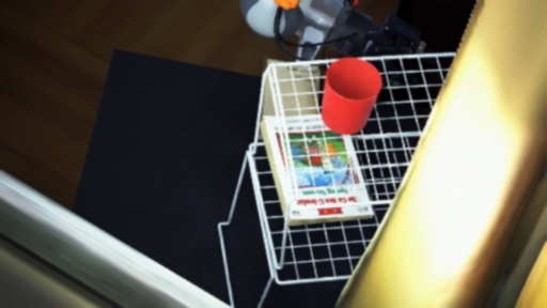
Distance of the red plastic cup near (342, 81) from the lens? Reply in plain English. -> Looks like 1.92 metres.
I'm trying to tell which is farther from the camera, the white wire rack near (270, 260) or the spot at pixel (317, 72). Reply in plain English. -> The spot at pixel (317, 72) is the more distant one.
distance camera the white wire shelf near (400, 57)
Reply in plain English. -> Depth: 2.00 metres.
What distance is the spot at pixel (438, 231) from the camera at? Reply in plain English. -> About 1.53 metres.
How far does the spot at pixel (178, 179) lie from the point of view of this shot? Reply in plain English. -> I'd say 2.30 metres.
